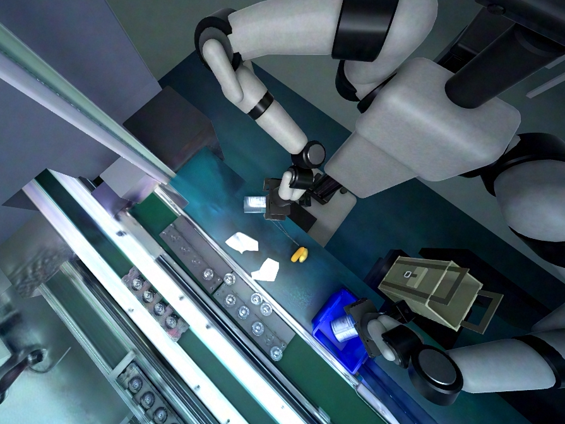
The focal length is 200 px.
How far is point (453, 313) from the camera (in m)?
0.691
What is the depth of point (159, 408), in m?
0.588
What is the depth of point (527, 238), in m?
0.273
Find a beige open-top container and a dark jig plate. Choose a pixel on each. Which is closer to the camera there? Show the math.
Beige open-top container: pixel (422, 286), depth ≈ 73.1 cm
Dark jig plate: pixel (275, 330), depth ≈ 63.7 cm
Depths: 63.7 < 73.1
Closer: dark jig plate
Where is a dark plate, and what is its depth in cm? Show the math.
Pixel: (187, 246)
Edges: (169, 224), (221, 282)
Size in the image = √((221 − 169)² + (282 − 224)²) = 78 px
True size ≈ 26.6 cm
Distance from the camera = focal length × true size ÷ size in the image = 200 × 26.6 ÷ 78 = 68.2 cm
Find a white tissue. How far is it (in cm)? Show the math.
Pixel: (241, 241)
Edges: (231, 236), (255, 250)
Size in the image = √((255 − 231)² + (250 − 236)²) = 28 px
True size ≈ 9.7 cm
Distance from the camera = focal length × true size ÷ size in the image = 200 × 9.7 ÷ 28 = 69.3 cm
